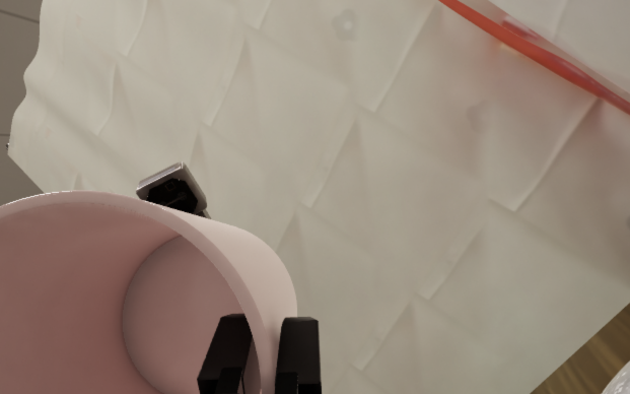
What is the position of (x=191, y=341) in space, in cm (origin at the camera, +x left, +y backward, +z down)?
(5.4, -15.8, 6.2)

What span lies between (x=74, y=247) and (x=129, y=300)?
2.42 inches

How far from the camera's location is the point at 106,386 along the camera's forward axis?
0.135 meters

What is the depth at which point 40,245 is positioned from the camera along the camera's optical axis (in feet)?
0.310

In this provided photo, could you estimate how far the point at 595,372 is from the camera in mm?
392

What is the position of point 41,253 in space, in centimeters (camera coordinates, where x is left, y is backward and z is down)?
(7.3, -9.8, 1.5)

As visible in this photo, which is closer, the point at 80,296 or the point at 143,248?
the point at 80,296

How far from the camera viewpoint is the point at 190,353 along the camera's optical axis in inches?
6.21

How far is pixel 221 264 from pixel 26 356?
0.083 metres

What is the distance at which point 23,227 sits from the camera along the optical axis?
0.270ft

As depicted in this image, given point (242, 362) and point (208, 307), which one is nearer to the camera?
point (242, 362)

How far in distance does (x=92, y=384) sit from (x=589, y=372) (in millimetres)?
479

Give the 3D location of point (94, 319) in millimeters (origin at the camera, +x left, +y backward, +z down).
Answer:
(85, -141, 47)

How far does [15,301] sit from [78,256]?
1.9 centimetres

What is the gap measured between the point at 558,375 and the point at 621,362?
0.085 m

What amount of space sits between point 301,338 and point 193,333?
10.1cm

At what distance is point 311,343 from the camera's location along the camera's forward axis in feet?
0.245

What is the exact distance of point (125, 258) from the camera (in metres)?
0.145

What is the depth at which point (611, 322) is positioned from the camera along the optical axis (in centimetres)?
42.4

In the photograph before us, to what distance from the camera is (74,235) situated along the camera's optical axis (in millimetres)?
101

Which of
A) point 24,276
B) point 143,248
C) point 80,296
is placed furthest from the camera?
point 143,248

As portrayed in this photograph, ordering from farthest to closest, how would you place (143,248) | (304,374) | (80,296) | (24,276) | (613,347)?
(613,347) > (143,248) > (80,296) > (24,276) > (304,374)

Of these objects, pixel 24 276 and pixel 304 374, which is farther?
pixel 24 276
